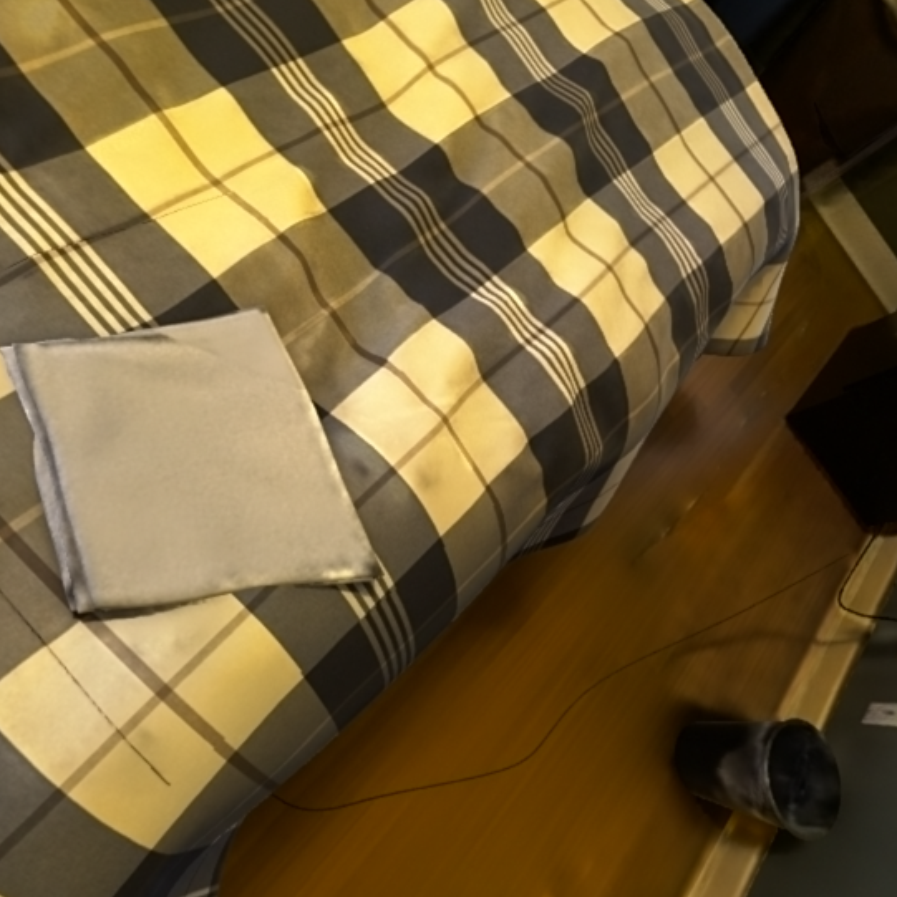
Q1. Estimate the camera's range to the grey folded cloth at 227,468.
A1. 0.407 metres

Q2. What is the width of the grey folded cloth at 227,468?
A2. 0.203 metres

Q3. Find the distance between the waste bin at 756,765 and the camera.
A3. 1.139 metres

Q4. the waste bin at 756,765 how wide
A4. 0.217 metres

